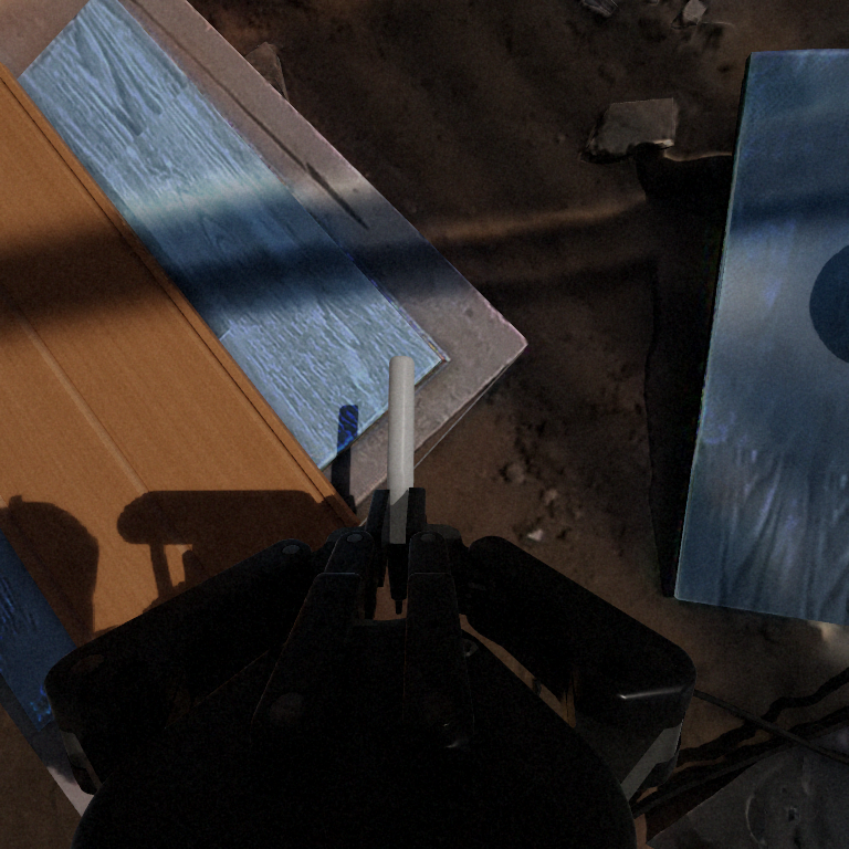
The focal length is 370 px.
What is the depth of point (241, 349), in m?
0.262
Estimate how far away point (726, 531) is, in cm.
27.5
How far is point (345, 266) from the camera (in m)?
0.255
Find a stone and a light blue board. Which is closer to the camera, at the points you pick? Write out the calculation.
Stone: at (633, 119), depth ~ 33.4 cm
Light blue board: at (181, 212), depth ~ 27.2 cm
Compare the depths: 27.2 < 33.4
Answer: light blue board
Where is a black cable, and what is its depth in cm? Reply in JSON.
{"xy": [700, 693], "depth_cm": 26.8}
